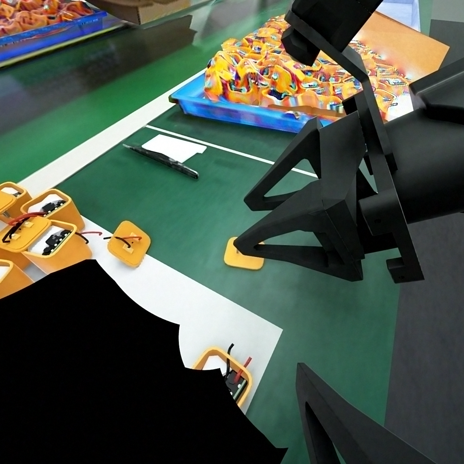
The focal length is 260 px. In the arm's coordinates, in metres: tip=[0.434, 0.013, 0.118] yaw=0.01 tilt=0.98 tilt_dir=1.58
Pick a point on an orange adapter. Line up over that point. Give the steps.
Orange adapter: pixel (17, 237)
Where the gripper would land: (224, 385)
Gap right in the picture ~ -0.154 m
Gap up in the picture ~ 0.096 m
Picture right, in the arm's axes = (cos(yaw), sin(yaw)) = (cos(0.01), sin(0.01)) = (1.000, 0.010)
Picture up, in the arm's axes = (-sin(yaw), cos(yaw)) = (-0.010, 1.000)
Move = gap right * picture right + gap up * picture up = -0.154 * (1.000, 0.010) + 0.096 * (-0.010, 1.000) = (-0.155, 0.094) m
New position = tip + move = (0.434, 0.013) + (-0.155, 0.094) = (0.279, 0.107) m
Length of the move = sqrt((-0.155)**2 + 0.094**2) = 0.181 m
Lined up to begin with (within 0.02 m)? 0.181 >= 0.02, so no
